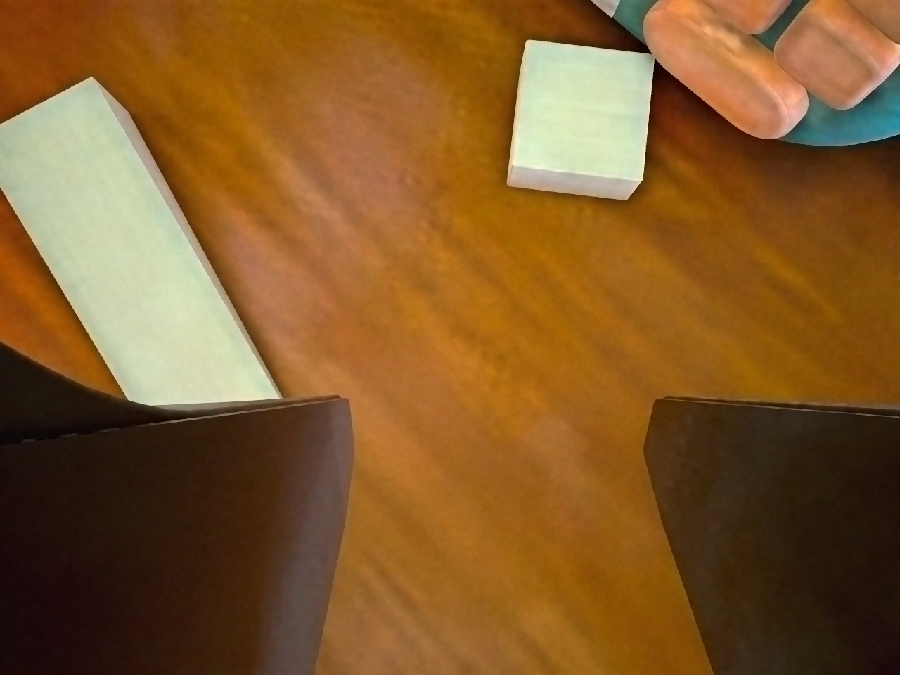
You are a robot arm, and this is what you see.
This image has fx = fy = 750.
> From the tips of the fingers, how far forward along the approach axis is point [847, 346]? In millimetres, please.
approximately 53 mm
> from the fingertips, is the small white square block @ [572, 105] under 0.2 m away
yes
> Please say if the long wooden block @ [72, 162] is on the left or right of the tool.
left
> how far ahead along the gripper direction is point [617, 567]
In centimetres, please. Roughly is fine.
approximately 2 cm
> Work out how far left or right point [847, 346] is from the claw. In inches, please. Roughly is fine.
3 in right
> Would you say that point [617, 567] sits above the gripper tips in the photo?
no
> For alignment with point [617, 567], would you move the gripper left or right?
right
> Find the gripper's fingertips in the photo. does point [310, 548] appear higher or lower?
lower
